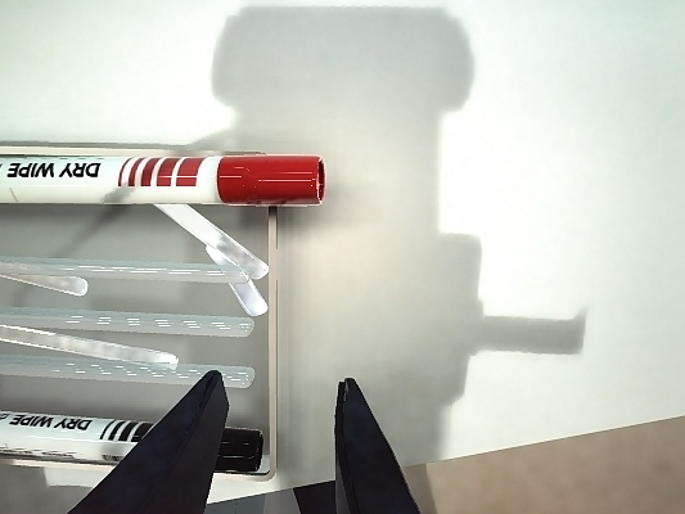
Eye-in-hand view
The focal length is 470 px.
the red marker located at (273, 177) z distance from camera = 134 mm.
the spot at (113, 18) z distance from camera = 154 mm.
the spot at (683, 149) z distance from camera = 159 mm.
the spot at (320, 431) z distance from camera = 187 mm.
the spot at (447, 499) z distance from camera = 1051 mm.
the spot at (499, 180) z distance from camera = 163 mm.
